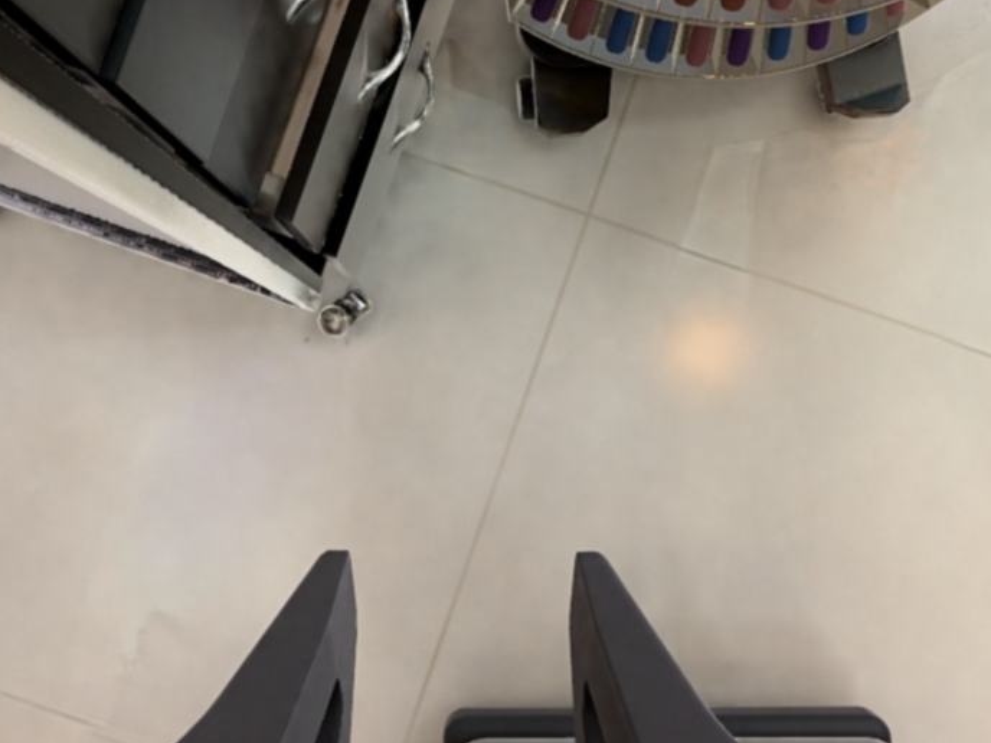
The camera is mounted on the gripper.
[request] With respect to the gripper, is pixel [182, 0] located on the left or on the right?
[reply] Left
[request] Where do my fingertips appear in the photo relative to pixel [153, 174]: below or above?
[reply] Below
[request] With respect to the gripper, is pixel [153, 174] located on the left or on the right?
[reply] Left
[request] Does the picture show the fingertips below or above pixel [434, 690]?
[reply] Above
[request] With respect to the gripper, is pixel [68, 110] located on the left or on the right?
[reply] Left
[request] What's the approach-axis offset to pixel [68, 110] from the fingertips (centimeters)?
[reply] 30.3 cm
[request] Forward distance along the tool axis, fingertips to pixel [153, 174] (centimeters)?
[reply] 38.0 cm
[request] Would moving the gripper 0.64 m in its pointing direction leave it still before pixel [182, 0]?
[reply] No
